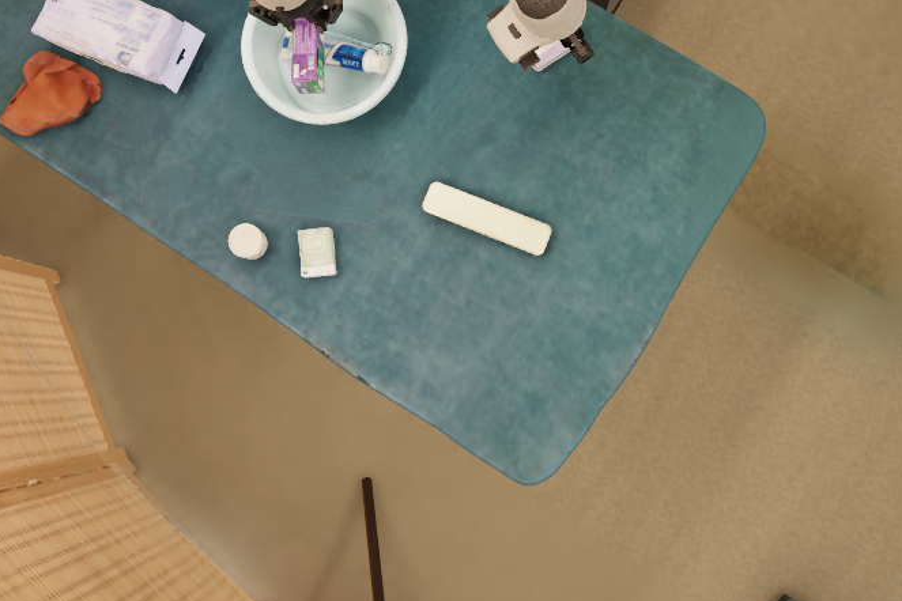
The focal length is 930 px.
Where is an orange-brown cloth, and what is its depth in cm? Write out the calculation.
Position in the image: (46, 105)
Endpoints: (38, 131), (71, 61)
Apparent size = √((71 − 38)² + (131 − 61)²) = 77 px
Real size ≈ 12.8 cm
Distance from the camera = focal length × real size / apparent size = 930 × 12.8 / 77 = 154.6 cm
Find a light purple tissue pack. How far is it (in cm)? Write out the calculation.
Position in the image: (132, 23)
Endpoints: (46, 1), (191, 61)
Apparent size = √((191 − 46)² + (61 − 1)²) = 157 px
Real size ≈ 25.1 cm
Distance from the camera = focal length × real size / apparent size = 930 × 25.1 / 157 = 148.7 cm
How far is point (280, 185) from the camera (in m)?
1.488
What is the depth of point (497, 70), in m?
1.482
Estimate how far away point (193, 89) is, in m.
1.525
